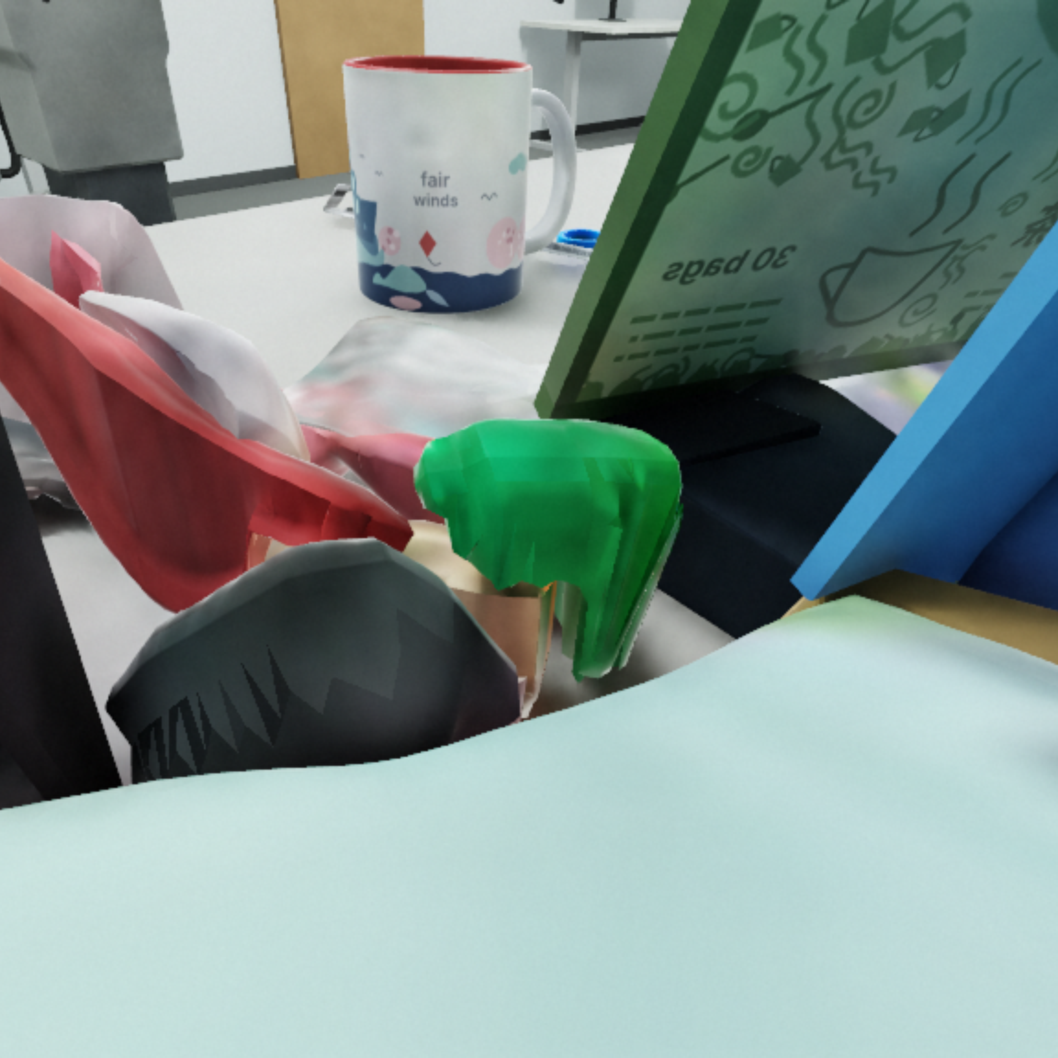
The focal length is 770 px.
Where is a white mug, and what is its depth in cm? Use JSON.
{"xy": [450, 212], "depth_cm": 32.5}
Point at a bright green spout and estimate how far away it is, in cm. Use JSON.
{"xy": [618, 542], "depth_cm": 12.8}
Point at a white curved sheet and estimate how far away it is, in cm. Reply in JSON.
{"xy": [184, 353], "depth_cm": 14.6}
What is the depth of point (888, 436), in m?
0.203
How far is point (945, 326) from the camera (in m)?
0.231
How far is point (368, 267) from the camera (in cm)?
35.2
